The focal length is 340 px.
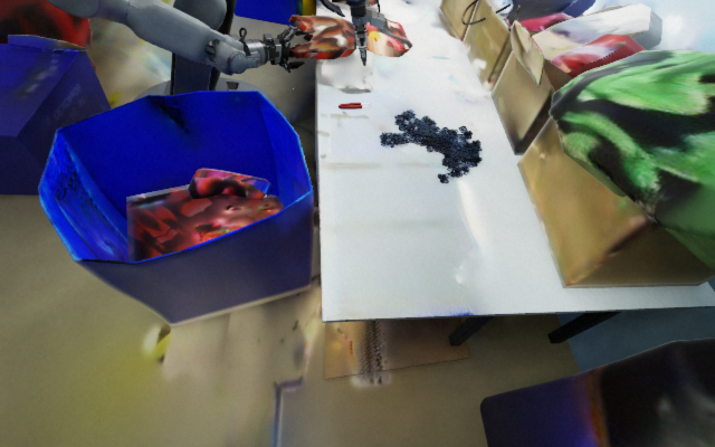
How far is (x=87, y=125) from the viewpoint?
83.7 cm

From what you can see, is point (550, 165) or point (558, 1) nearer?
point (550, 165)

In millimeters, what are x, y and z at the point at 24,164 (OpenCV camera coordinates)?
(-1194, -210, 1223)

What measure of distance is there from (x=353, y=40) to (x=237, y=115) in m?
0.49

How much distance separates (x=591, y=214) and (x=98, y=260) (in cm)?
96.3

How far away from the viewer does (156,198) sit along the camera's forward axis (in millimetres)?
986

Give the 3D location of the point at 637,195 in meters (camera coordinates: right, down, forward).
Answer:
(0.472, -0.048, 0.577)

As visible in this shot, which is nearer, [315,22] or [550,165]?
[550,165]

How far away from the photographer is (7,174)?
125.5 centimetres

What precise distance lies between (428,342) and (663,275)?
67.6 centimetres

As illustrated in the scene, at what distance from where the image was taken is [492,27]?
1.12 metres

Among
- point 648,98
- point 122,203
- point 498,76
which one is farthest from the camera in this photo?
point 498,76

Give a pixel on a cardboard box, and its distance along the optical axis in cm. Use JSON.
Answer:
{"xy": [493, 43], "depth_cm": 111.9}

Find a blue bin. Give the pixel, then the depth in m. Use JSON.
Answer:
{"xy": [275, 257], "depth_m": 0.918}

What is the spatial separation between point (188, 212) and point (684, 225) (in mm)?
1068

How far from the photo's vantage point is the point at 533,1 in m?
1.08

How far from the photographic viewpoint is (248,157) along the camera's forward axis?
112.6cm

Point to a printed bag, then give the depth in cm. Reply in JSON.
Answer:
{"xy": [254, 187], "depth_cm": 102.0}

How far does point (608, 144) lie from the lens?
618 mm

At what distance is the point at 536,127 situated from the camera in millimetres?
915
